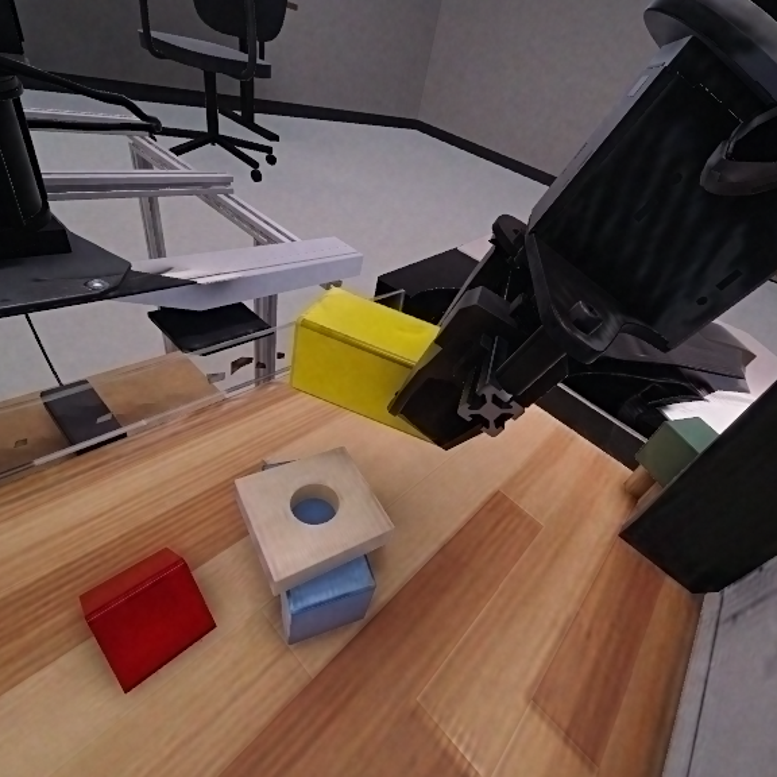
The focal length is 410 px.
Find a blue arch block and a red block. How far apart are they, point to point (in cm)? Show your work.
Blue arch block: at (321, 600), depth ≈ 13.4 cm
Red block: at (131, 634), depth ≈ 12.9 cm
Gap across the image ≈ 5.9 cm
Depth gap = 13.4 - 12.9 = 0.5 cm
Distance = √(gap across the image² + depth gap²) = √(5.9² + 0.5²) = 5.9 cm
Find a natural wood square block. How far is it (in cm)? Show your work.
Pixel: (320, 549)
Opposite edges: (251, 539), (372, 492)
Apparent size = √((372 - 251)² + (539 - 492)²) = 130 px
Physical size ≈ 4.4 cm
Distance from the camera = focal length × physical size / apparent size = 410 × 4.4 / 130 = 13.9 cm
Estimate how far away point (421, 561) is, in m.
0.18
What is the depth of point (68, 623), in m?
0.14
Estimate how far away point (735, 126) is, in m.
0.07
